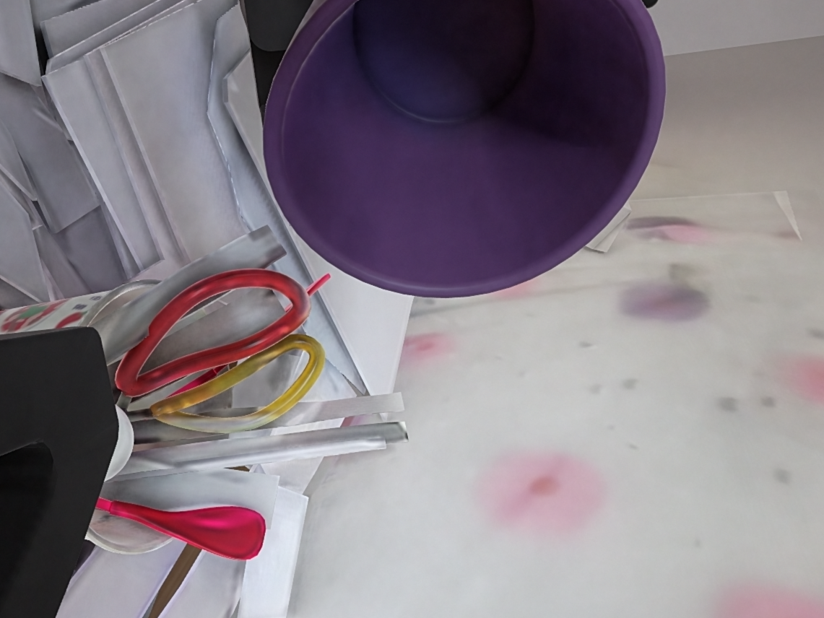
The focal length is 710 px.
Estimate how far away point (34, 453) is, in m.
0.07
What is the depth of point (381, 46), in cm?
16.7
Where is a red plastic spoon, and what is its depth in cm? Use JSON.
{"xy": [221, 525], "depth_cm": 33.3}
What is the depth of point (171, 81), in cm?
41.1
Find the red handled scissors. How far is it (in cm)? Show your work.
Position in the image: (261, 351)
Opposite edges: (115, 384), (300, 333)
Apparent span = sqrt((300 - 115)**2 + (384 - 333)**2) = 192 px
Real span ~ 9.2 cm
Depth = focal length * real span / apparent span = 710 * 9.2 / 192 = 34.0 cm
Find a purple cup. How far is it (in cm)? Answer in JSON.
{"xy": [491, 110], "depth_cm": 17.5}
